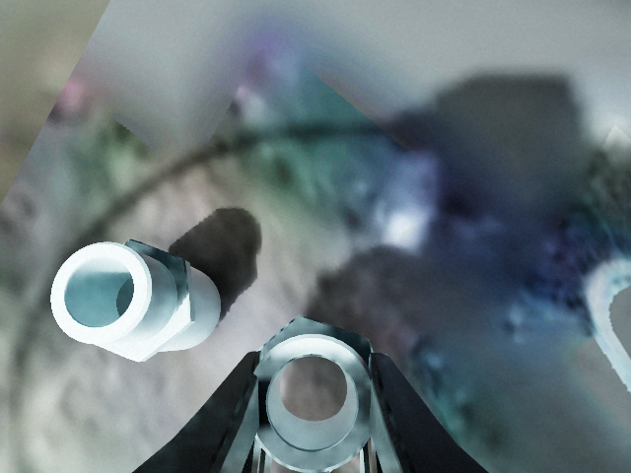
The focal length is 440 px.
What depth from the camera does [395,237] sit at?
17.2 centimetres

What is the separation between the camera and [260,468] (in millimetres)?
86

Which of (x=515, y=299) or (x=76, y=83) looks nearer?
(x=515, y=299)

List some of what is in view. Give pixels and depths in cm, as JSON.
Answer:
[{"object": "pipe adapter", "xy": [287, 432], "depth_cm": 8.9}, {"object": "pipe fitting", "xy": [169, 311], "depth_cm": 12.2}]

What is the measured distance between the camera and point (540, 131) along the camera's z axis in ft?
0.59

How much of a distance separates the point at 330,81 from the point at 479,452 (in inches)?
6.11

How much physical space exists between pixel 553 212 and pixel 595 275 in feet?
0.09

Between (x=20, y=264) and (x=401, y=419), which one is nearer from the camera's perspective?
(x=401, y=419)

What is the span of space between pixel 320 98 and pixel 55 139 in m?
0.11

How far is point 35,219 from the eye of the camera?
0.18m

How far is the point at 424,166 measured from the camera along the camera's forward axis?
0.584 ft

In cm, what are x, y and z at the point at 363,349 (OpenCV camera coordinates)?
(1.1, 2.7, 10.4)

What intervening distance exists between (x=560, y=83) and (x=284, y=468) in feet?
0.62

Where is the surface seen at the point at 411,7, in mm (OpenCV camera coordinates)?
(43, -102, 195)

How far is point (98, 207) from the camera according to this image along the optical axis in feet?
0.58

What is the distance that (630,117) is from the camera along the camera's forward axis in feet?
0.59

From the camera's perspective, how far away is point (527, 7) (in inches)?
7.63

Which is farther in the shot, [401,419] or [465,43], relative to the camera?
[465,43]
